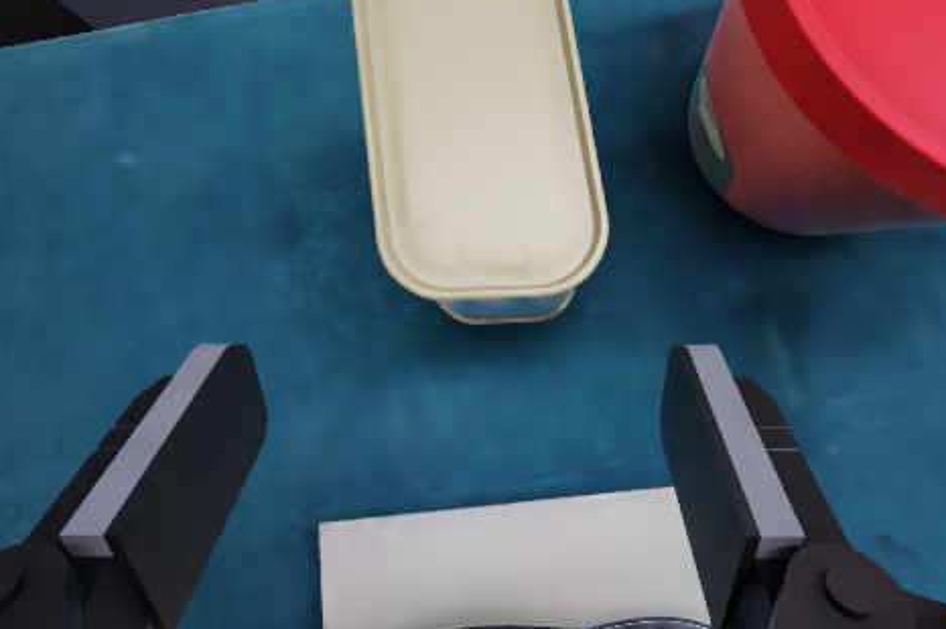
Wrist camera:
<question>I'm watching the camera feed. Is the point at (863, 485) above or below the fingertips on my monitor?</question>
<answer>below</answer>
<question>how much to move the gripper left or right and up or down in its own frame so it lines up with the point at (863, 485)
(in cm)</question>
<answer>12.4 cm right, then 9.5 cm down</answer>
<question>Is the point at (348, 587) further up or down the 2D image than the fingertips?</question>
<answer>down</answer>
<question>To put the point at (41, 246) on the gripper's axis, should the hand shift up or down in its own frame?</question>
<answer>down</answer>
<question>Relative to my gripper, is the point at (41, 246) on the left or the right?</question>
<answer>left</answer>
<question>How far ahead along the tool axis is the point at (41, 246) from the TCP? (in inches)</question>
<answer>4.3 in</answer>
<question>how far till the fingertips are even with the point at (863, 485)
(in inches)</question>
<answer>2.1 in</answer>
